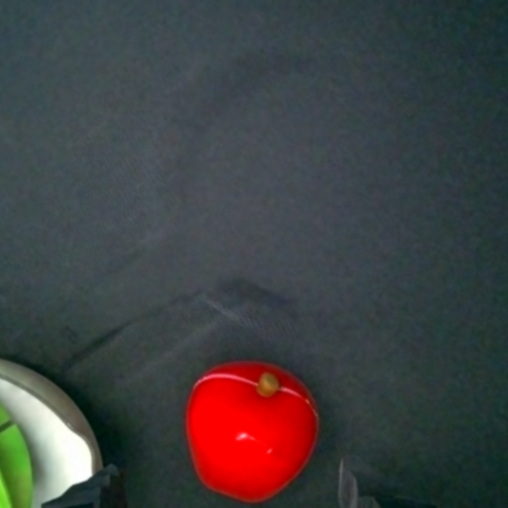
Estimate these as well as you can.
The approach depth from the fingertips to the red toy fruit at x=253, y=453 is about 17 millimetres.
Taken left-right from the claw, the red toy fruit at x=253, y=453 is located 7 millimetres to the right.
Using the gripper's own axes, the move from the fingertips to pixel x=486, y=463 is 121 millimetres to the right, 39 millimetres down and 73 millimetres forward.
